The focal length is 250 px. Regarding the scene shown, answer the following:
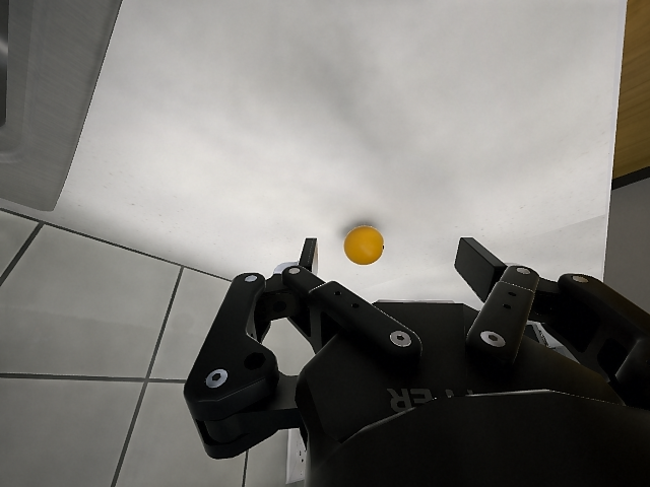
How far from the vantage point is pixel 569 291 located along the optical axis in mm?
101

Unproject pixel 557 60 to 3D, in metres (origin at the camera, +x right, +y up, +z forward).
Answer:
(0.186, 0.147, 0.203)

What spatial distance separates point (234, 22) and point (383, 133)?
0.502 ft

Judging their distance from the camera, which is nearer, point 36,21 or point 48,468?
point 36,21

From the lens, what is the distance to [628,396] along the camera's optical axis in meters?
0.068

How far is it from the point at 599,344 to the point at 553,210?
1.224 feet

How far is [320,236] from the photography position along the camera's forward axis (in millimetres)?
422

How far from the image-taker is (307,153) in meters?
0.278

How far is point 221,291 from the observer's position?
1.787ft

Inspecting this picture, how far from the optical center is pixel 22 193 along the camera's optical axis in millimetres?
320

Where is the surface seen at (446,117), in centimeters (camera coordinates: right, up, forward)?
(11.7, 12.1, 24.3)

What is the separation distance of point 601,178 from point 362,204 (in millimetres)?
295

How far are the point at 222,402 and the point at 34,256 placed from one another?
0.485 m

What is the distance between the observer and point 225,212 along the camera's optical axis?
36.4 centimetres

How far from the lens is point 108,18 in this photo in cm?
17.6

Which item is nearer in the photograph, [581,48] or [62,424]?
[581,48]

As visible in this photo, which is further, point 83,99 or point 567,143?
point 567,143
